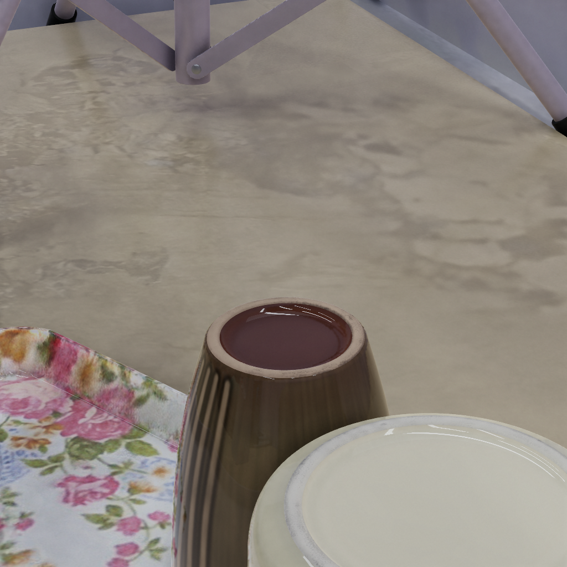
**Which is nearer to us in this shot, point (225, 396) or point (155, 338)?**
Point (225, 396), I think.

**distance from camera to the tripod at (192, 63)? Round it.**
It's 72 cm away.

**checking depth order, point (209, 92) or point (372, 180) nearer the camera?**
Going with point (372, 180).

